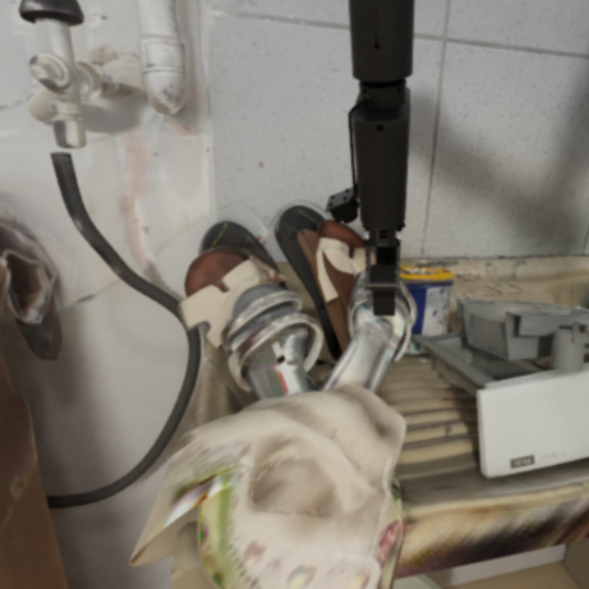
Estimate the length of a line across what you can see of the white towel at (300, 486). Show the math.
Real size: about 14.6 cm
Endpoints: (160, 486), (399, 486)
Apparent size = 399 - 160 = 239 px
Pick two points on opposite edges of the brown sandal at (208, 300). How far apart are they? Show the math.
Real size: about 11.9 cm
Endpoints: (184, 327), (248, 256)
Apparent size = sqrt((248 - 184)^2 + (327 - 256)^2) = 96 px
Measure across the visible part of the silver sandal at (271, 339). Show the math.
Real size: about 11.0 cm
Endpoints: (224, 348), (323, 331)
Apparent size = sqrt((323 - 224)^2 + (348 - 331)^2) = 100 px
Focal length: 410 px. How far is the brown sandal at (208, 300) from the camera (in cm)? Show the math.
Depth = focal length * real size / apparent size = 410 * 11.9 / 96 = 50.8 cm
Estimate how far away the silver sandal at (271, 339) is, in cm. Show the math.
Depth = focal length * real size / apparent size = 410 * 11.0 / 100 = 45.1 cm
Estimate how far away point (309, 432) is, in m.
0.241
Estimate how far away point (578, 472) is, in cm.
32.8
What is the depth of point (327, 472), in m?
0.231
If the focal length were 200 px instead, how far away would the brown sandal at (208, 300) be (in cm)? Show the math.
Depth = focal length * real size / apparent size = 200 * 11.9 / 96 = 24.8 cm
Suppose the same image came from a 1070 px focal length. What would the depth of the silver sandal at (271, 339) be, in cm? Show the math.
Depth = focal length * real size / apparent size = 1070 * 11.0 / 100 = 117.7 cm
